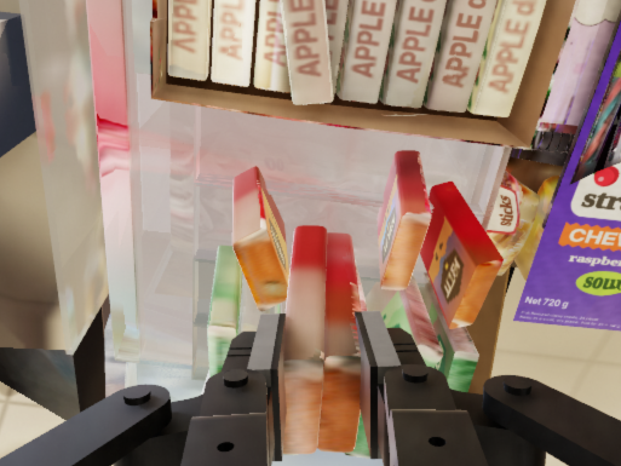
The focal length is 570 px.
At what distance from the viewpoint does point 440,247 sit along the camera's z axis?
0.262 metres

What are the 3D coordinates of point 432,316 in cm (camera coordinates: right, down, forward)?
(6.0, 4.1, 28.0)

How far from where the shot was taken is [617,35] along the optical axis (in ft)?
1.715

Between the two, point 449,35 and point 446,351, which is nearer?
point 449,35

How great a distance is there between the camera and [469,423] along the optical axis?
0.087m

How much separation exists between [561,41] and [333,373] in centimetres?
15.7

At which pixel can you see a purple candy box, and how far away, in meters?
[609, 246], 0.631 meters

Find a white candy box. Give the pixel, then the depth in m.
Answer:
(191, 12), 0.229 m

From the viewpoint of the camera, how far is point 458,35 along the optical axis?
0.231 metres

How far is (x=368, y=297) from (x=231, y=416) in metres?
0.218

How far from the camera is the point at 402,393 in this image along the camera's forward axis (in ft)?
0.350

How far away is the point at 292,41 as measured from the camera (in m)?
0.219

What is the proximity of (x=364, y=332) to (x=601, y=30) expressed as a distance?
53.9cm

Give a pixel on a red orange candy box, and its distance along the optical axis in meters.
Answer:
(262, 213), 0.228 meters

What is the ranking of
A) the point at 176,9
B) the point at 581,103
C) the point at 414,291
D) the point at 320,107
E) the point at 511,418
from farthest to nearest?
the point at 581,103 > the point at 414,291 > the point at 320,107 > the point at 176,9 > the point at 511,418

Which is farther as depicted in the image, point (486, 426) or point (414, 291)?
point (414, 291)

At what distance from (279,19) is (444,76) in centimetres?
7.1

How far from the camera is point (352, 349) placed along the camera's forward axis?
0.465ft

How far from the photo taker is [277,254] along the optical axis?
0.227m

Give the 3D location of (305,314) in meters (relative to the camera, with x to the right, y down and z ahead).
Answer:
(-0.001, 0.022, 0.153)
